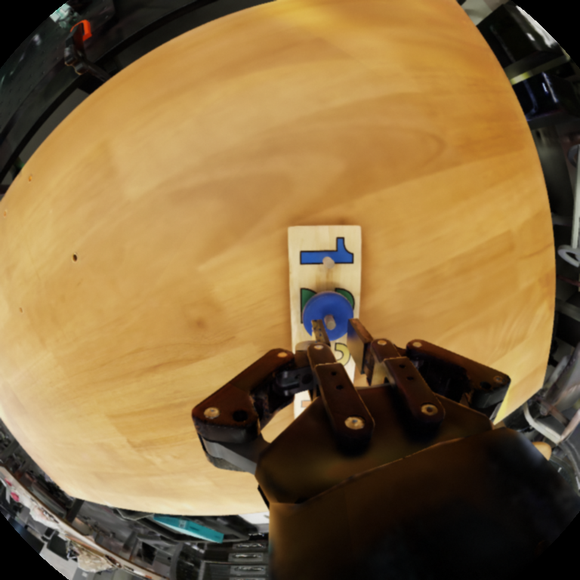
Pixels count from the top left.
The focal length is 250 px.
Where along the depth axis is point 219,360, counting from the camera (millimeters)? 213 mm
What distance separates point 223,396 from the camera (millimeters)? 85 mm
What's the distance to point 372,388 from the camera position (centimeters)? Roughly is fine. 9 cm
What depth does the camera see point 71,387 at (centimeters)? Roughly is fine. 23 cm
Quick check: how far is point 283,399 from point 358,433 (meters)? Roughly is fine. 0.06 m
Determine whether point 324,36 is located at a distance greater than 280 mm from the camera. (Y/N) N
